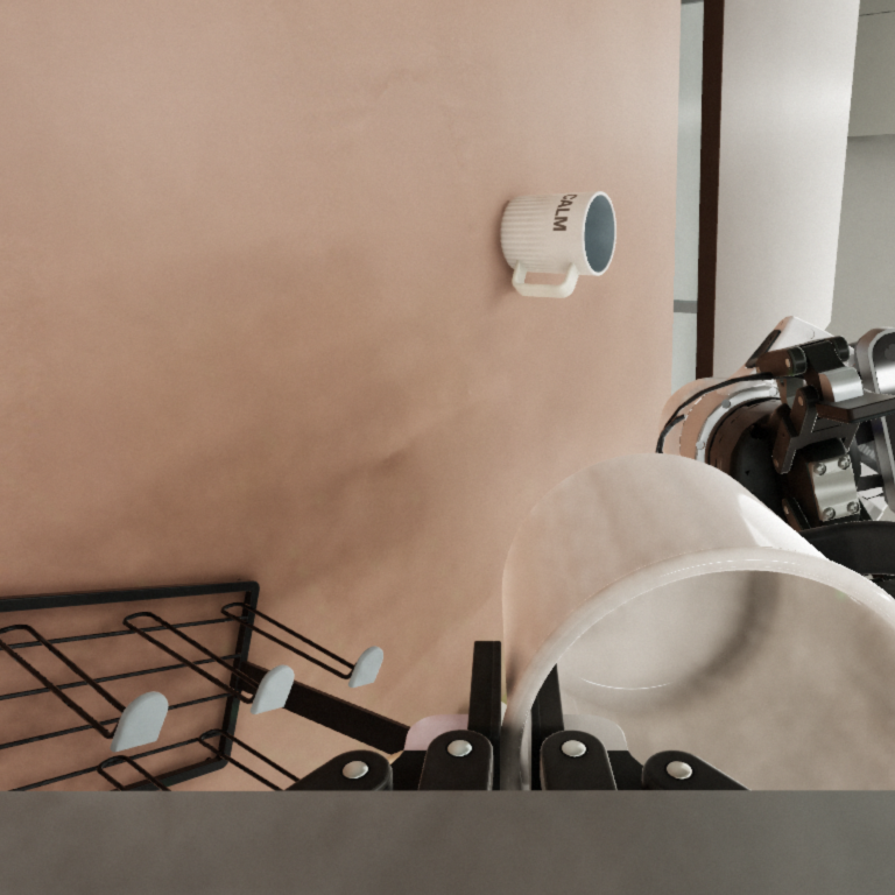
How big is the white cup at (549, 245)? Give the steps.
Real size ≈ 11.7 cm
Edge pixels: (502, 248), (615, 242)
Size in the image = sqrt((615 - 502)^2 + (248 - 242)^2) = 113 px
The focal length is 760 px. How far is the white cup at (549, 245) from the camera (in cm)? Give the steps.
Distance from the camera = focal length * real size / size in the image = 760 * 11.7 / 113 = 78.7 cm
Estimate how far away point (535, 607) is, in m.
0.17
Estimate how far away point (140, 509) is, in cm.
46.4
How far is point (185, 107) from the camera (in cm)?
45.3
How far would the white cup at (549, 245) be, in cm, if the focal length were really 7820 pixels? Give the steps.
Distance from the camera = focal length * real size / size in the image = 7820 * 11.7 / 113 = 809.7 cm
